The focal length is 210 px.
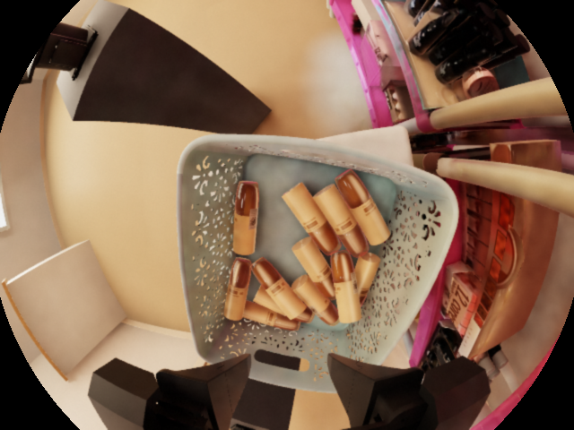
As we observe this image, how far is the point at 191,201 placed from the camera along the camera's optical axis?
15.4 cm

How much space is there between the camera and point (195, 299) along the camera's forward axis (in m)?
0.182

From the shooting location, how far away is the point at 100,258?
1136mm

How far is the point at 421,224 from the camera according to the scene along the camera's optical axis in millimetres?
154

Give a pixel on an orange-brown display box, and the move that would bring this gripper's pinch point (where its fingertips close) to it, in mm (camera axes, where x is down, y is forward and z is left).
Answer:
[507,247], offset (-70, 13, -262)

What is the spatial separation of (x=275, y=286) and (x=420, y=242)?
16.9 cm

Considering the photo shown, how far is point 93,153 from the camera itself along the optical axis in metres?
0.878

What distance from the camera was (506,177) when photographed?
0.363 ft

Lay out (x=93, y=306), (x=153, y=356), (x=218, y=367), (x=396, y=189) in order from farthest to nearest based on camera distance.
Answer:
1. (x=93, y=306)
2. (x=153, y=356)
3. (x=396, y=189)
4. (x=218, y=367)

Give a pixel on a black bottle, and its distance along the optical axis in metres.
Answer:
[450, 65], 0.167 metres

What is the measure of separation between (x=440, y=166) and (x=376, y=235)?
0.163 m

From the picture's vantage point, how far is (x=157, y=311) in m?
1.131

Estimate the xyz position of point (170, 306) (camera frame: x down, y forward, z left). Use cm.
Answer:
(58.6, 107.6, 74.1)

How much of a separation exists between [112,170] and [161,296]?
0.834 metres

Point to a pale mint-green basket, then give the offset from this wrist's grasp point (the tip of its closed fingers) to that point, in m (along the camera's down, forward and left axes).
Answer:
[311,172], offset (-0.157, 0.099, -0.026)

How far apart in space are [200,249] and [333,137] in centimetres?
18.5

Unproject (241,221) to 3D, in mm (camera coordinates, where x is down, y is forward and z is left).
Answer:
(8, 229, 51)

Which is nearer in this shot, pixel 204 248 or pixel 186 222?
pixel 186 222

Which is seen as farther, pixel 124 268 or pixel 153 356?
pixel 124 268

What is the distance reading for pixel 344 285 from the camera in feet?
0.711
